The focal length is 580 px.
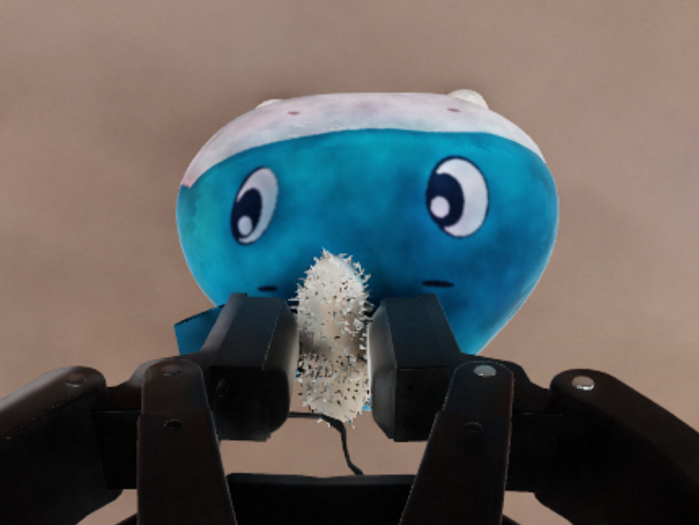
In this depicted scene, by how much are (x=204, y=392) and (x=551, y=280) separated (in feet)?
0.983

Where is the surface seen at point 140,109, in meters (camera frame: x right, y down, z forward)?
(-0.126, -0.091, 0.324)

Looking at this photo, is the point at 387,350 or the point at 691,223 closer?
the point at 387,350

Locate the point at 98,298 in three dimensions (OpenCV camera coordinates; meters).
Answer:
(-0.165, 0.025, 0.356)

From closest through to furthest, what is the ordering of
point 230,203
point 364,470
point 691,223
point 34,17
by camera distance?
point 230,203 < point 34,17 < point 691,223 < point 364,470

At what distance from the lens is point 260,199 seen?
169mm

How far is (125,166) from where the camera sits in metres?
0.333

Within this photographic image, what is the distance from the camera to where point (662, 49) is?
31.6cm

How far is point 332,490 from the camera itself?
0.258 feet

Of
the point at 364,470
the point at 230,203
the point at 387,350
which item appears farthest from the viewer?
the point at 364,470

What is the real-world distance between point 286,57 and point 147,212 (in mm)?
127

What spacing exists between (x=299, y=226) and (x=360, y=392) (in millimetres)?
51

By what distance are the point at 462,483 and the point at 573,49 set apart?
1.035ft

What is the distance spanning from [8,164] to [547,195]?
0.326 m

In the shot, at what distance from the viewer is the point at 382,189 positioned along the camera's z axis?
16.6cm

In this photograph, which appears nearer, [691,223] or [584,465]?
[584,465]

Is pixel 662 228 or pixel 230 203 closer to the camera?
pixel 230 203

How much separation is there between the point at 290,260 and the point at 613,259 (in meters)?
0.266

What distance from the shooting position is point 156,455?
0.076m

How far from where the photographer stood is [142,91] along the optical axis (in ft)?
1.053

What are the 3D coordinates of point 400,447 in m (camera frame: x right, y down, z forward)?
(0.036, 0.129, 0.389)

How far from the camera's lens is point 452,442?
0.267 feet

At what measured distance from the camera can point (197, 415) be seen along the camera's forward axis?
0.286ft
